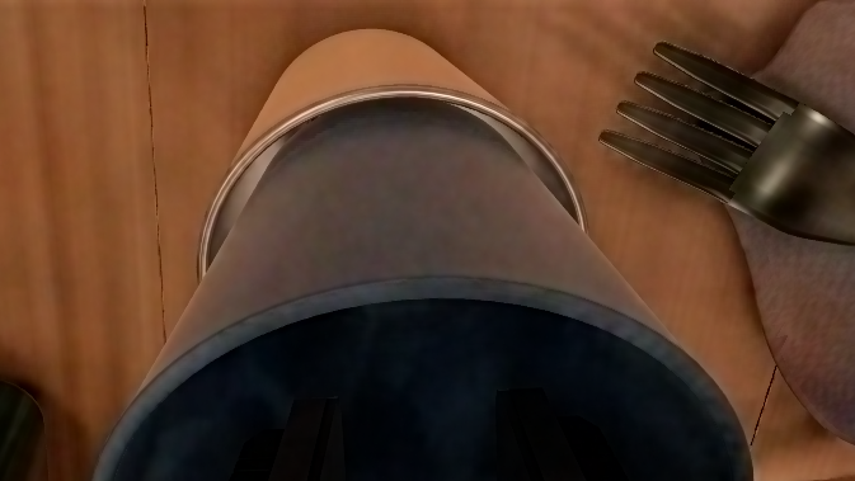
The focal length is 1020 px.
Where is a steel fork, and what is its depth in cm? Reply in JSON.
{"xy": [832, 174], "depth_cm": 21.5}
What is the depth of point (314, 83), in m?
0.170
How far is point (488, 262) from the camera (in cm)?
10.8
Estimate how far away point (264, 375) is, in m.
0.181
